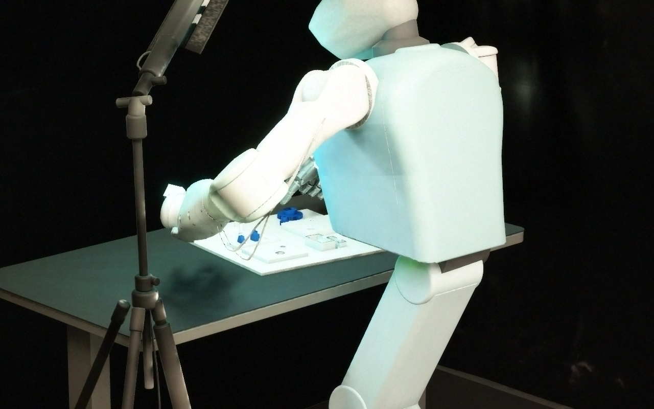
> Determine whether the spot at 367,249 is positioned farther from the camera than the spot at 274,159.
Yep
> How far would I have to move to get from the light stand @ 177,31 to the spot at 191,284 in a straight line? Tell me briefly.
From the light stand @ 177,31 to the spot at 191,284 it is 0.62 meters.
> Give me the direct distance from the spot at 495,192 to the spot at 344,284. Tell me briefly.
The spot at 495,192 and the spot at 344,284 are 0.41 meters apart.
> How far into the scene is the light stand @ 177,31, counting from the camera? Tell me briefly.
In this image, the depth of the light stand @ 177,31 is roughly 3.85 meters.
